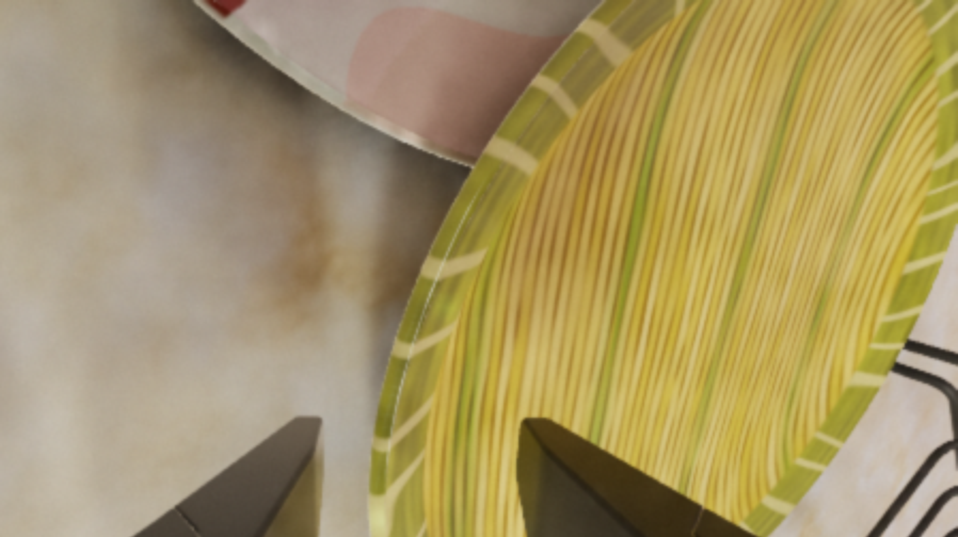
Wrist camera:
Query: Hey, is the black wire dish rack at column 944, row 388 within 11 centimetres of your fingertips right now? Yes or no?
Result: no
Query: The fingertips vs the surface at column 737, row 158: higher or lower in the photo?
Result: lower
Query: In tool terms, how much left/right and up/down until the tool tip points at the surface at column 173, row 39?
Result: left 3.4 centimetres, up 5.9 centimetres
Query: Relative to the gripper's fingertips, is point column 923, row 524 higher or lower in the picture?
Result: lower
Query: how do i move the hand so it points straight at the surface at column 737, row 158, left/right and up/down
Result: right 6.5 centimetres, up 3.8 centimetres
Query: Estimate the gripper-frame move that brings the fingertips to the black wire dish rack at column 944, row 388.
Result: right 17.0 centimetres, down 4.2 centimetres, forward 10.1 centimetres
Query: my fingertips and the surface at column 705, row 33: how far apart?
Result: 8.2 centimetres
